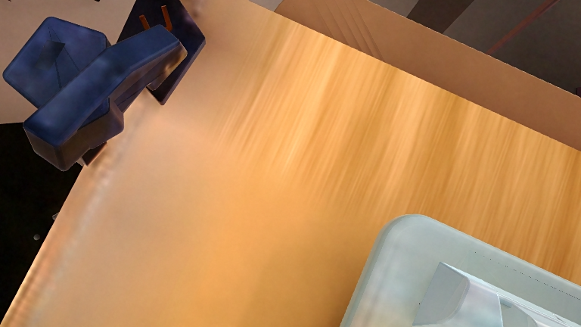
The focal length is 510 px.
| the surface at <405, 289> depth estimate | 22.7 centimeters. |
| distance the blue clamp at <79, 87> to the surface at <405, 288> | 17.5 centimeters. |
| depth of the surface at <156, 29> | 27.4 centimeters. |
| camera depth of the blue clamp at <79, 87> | 23.8 centimeters. |
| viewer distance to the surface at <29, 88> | 23.9 centimeters. |
